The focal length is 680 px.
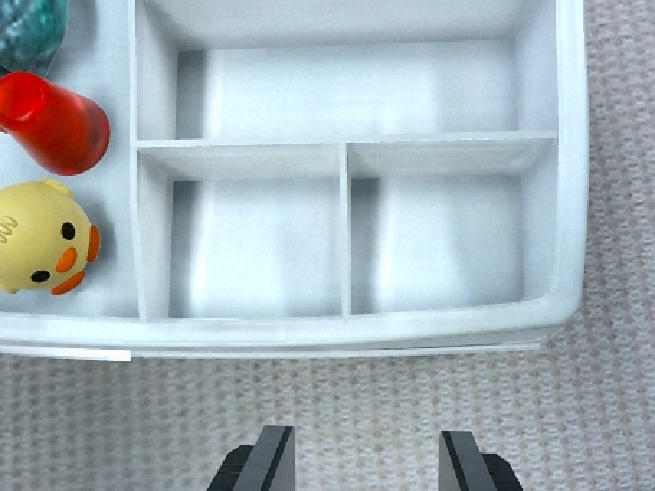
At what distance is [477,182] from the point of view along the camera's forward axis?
0.215 meters

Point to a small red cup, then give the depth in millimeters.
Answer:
[28,105], 194 millimeters

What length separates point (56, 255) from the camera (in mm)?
198

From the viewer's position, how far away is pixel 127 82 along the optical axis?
0.229m

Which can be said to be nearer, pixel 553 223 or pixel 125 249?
pixel 553 223

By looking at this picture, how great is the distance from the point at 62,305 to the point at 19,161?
5.2cm

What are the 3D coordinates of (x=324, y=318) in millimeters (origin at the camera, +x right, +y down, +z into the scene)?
(-1, 21, 191)

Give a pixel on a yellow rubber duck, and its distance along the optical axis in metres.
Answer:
(41, 236), 0.192 metres

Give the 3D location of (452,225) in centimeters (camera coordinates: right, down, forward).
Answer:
(3.9, -0.6, 21.3)

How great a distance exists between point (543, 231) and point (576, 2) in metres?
0.061

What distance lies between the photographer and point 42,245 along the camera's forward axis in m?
0.193

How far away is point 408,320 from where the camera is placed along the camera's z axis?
189 millimetres

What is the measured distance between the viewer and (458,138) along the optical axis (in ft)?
0.591

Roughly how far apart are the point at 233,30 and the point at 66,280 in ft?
0.310

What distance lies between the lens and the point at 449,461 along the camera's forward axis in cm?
13.7

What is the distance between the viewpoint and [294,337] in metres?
0.190

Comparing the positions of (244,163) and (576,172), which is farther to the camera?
(244,163)

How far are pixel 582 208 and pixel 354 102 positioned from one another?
8.1 cm

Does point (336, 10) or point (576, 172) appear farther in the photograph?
point (336, 10)
